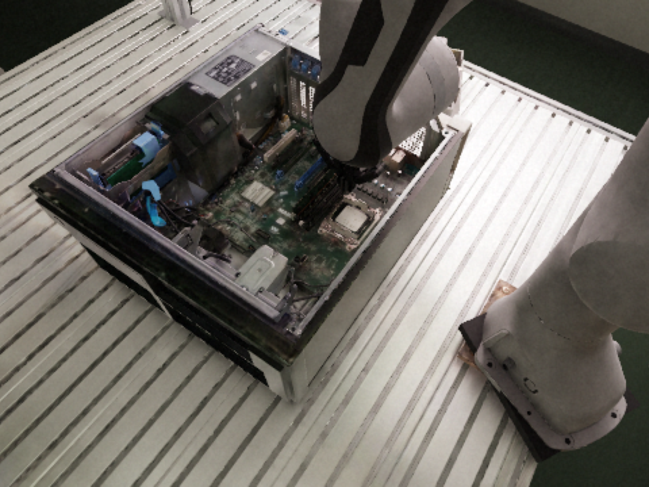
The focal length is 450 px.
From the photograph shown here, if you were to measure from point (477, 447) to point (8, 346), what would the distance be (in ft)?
2.218

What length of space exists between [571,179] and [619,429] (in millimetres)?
1009

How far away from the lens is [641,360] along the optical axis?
1484mm

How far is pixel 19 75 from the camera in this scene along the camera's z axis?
980 millimetres

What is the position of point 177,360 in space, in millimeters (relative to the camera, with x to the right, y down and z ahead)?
(-206, 166, 664)

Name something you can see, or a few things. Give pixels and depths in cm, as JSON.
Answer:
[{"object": "ram stick", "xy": [329, 176], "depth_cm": 78.9}, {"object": "silver cpu", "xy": [345, 221], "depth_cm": 74.9}]

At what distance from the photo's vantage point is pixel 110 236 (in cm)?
56.6

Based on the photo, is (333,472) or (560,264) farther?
(333,472)

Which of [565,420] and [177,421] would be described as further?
[177,421]

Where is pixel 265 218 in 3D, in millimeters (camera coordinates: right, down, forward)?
(-95, -41, 755)

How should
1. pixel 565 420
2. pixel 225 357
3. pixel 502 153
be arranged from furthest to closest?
pixel 502 153, pixel 225 357, pixel 565 420

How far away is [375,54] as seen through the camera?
14.70 inches

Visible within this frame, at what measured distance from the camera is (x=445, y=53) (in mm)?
474

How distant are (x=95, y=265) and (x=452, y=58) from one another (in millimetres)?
613

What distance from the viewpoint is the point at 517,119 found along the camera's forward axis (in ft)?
3.043

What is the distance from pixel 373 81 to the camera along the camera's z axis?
1.283 feet

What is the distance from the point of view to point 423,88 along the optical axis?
1.510ft

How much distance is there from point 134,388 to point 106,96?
23.87 inches
